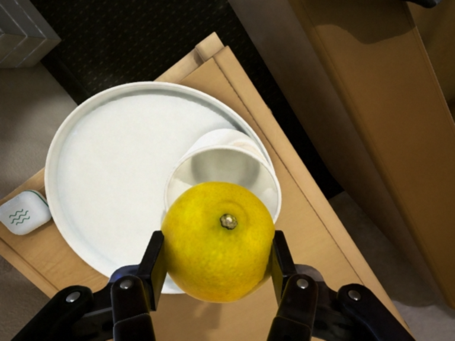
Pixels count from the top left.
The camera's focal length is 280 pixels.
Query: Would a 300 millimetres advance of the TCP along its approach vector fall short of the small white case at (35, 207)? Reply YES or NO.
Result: NO
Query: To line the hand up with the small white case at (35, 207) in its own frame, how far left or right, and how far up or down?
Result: left 217 millimetres and down 61 millimetres
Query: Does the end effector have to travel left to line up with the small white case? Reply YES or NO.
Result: YES
